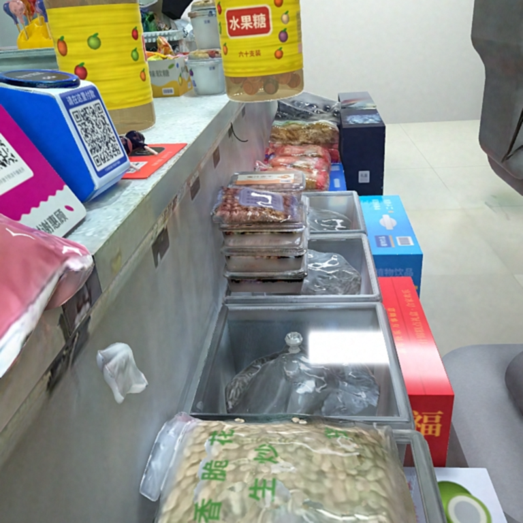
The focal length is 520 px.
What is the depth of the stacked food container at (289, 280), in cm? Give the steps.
Real span ~ 14.6 cm
Edges: (228, 283), (307, 270)
Apparent span = sqrt((307 - 228)**2 + (283 - 270)**2) = 80 px
Distance = focal length * real span / apparent span = 520 * 14.6 / 80 = 94.9 cm
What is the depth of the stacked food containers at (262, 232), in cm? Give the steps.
Real span ~ 14.8 cm
Edges: (225, 244), (307, 220)
Apparent span = sqrt((307 - 225)**2 + (244 - 220)**2) = 85 px
Distance = focal length * real span / apparent span = 520 * 14.8 / 85 = 90.5 cm
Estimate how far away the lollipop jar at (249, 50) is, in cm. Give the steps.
Real span ~ 12.8 cm
Edges: (221, 52), (302, 47)
Apparent span = sqrt((302 - 221)**2 + (52 - 47)**2) = 81 px
Distance = focal length * real span / apparent span = 520 * 12.8 / 81 = 82.2 cm
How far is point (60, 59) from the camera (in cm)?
75.0
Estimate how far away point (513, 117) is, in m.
0.75
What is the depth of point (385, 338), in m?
0.79
